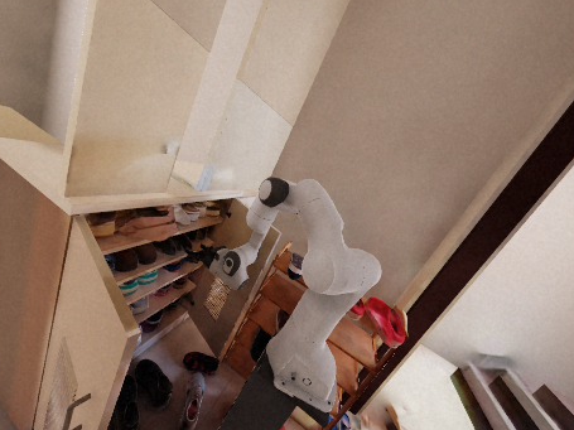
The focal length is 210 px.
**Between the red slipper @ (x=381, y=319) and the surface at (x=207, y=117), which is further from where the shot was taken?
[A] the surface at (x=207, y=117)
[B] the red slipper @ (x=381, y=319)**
A

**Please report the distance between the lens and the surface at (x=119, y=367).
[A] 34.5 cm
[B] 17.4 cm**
A

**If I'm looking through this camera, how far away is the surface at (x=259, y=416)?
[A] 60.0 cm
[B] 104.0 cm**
A

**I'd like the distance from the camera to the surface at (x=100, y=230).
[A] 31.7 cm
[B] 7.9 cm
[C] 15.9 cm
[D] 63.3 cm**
D

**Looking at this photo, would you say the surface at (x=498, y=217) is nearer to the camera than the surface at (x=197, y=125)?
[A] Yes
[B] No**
A

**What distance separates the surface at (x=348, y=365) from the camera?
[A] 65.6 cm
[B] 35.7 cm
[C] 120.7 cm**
C

